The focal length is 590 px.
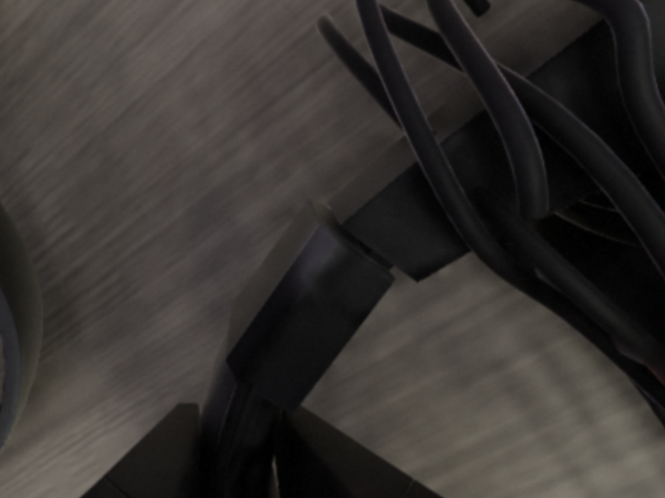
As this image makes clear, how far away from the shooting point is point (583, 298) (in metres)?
0.077

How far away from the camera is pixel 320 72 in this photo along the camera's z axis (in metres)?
0.144

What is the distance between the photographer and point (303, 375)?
0.082 meters

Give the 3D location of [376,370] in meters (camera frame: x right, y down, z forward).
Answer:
(0.010, 0.031, 0.152)

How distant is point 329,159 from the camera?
146 millimetres

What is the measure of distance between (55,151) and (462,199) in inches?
4.61

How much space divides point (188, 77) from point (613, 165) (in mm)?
103

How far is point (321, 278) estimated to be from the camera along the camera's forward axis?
0.262 ft

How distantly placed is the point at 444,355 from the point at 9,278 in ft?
0.344

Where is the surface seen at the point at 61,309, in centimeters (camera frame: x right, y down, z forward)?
(-7.7, 1.7, 15.6)

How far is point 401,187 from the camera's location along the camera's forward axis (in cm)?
8.3

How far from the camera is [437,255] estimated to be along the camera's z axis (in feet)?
0.270

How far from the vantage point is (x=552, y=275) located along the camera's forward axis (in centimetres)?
7.7

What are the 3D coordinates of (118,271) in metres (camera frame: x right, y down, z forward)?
(-0.058, 0.006, 0.153)

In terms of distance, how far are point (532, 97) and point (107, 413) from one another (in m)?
0.135

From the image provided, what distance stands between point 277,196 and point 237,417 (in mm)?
77

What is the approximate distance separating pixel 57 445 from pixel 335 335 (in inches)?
4.89

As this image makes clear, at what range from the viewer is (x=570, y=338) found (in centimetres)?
14.8
